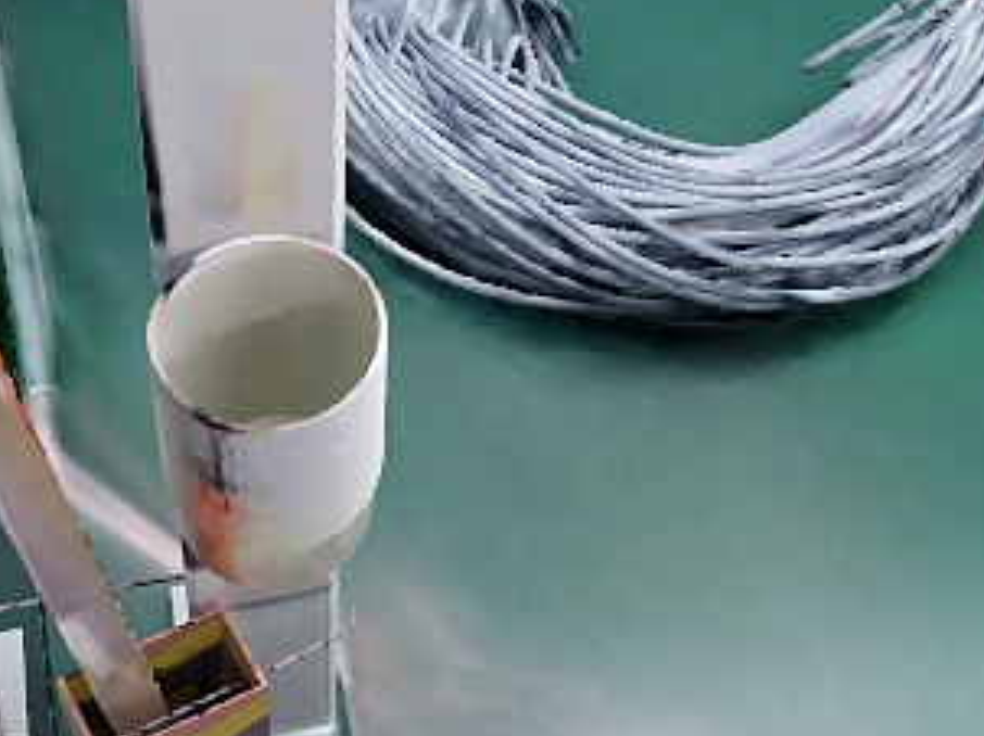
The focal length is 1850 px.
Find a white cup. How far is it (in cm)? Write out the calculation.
Location: (265, 421)
Edges: (267, 234), (267, 591)
Span in the image = 591 - 234 = 357 px
Actual span ≈ 11.6 cm
Distance from the camera = focal length * actual span / span in the image = 1850 * 11.6 / 357 = 60.1 cm
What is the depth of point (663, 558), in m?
0.919
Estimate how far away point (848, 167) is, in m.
0.955
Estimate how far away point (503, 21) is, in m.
1.065
